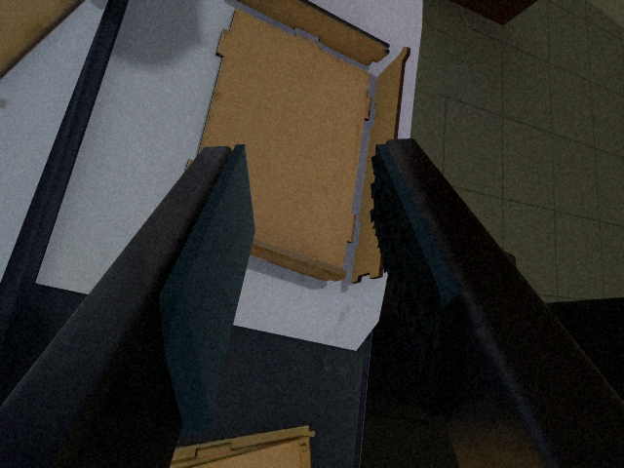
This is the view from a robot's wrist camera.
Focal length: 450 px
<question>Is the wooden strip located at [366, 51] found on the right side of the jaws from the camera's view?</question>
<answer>Yes.</answer>
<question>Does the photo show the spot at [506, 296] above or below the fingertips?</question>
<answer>Below.</answer>
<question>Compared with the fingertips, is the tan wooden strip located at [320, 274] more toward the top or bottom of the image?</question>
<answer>Bottom.</answer>
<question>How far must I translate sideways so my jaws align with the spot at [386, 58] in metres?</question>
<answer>0.05 metres right.</answer>
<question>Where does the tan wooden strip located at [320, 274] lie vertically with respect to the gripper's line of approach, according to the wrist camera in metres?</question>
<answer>0.08 metres down.</answer>
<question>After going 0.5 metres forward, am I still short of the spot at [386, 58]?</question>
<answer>No.</answer>
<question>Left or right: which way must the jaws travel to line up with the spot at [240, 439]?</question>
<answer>Left.</answer>
